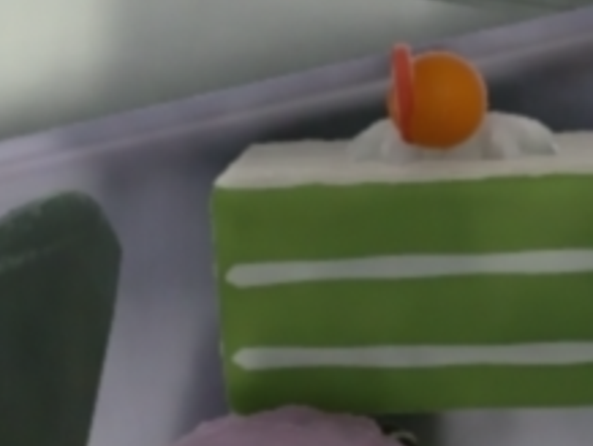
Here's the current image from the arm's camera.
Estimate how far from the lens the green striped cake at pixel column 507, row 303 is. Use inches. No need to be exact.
Roughly 6 in

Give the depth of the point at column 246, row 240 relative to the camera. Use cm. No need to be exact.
Roughly 15 cm

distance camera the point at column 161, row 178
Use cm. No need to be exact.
Roughly 18 cm

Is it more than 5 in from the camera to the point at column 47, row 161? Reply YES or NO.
YES

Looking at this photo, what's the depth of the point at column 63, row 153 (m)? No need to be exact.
Roughly 0.17 m

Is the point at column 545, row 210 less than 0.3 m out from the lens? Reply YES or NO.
YES

